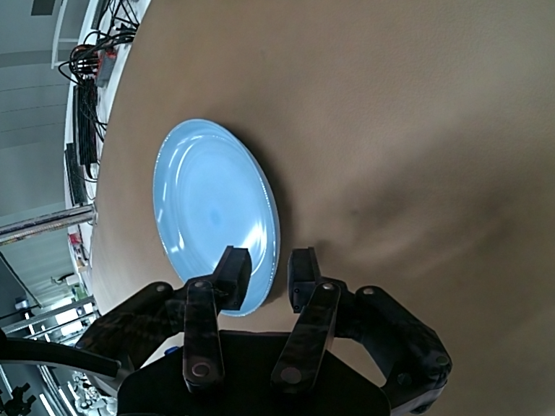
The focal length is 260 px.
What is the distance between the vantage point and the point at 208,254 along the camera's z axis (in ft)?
0.936

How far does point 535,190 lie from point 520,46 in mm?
82

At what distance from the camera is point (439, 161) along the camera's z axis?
0.428ft

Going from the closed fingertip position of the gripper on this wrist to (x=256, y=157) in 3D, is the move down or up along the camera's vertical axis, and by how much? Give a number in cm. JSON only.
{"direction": "up", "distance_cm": 7.8}

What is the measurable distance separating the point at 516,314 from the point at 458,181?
0.323 ft

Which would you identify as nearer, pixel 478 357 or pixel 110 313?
pixel 110 313

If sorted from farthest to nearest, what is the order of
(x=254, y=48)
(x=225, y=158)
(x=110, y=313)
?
(x=225, y=158), (x=254, y=48), (x=110, y=313)

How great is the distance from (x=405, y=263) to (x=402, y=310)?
0.073 metres

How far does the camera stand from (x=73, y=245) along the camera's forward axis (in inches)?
49.64

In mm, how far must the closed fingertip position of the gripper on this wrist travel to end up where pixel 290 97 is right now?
120

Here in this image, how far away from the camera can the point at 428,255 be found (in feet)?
0.474

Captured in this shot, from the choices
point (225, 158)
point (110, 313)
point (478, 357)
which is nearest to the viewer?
point (110, 313)

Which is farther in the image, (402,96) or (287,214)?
(287,214)

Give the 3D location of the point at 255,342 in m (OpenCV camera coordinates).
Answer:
(-0.008, 0.047, 0.083)

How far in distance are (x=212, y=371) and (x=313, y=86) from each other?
177mm

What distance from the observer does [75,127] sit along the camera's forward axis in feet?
1.934

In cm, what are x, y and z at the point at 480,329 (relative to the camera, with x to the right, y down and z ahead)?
(13.7, 8.2, 12.5)

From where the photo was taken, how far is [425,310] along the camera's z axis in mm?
151

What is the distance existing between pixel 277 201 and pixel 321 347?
15.0 cm

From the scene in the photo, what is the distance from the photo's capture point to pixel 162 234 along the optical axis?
1.007ft

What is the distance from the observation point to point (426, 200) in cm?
14.0

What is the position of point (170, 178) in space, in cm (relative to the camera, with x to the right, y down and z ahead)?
(-12.9, -3.5, 29.4)

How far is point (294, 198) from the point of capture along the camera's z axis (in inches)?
7.96

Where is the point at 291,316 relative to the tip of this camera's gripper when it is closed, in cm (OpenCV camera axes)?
(1.8, 6.7, 5.7)

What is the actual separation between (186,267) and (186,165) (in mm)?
124

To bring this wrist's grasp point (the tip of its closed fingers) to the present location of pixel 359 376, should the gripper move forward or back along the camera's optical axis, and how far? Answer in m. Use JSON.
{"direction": "back", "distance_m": 0.109}

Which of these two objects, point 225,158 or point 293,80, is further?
point 225,158
